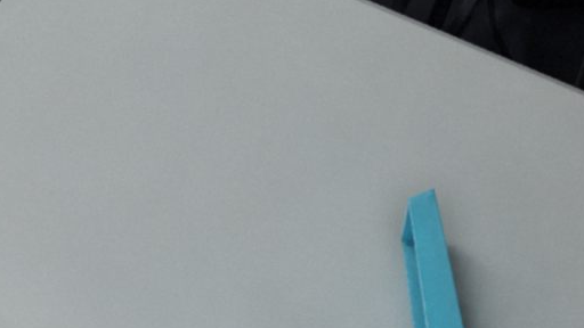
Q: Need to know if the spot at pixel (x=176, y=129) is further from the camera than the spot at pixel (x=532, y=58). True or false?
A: False.
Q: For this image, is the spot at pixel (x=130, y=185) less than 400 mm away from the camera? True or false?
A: True.
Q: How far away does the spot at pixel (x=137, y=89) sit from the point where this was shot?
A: 345 mm.
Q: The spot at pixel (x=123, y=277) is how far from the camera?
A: 322 mm.
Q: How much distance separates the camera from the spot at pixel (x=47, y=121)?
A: 341 mm.
